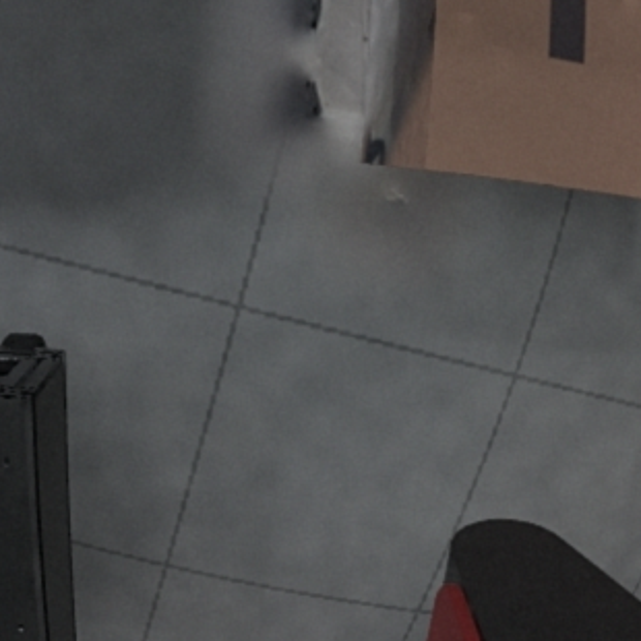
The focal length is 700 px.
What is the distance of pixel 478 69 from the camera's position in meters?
0.673

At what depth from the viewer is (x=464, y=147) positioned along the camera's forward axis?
68.9 centimetres

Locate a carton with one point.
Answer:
[559,56]

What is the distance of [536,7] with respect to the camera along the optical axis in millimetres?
666

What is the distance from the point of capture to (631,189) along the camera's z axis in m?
0.724

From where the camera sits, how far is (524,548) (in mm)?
133
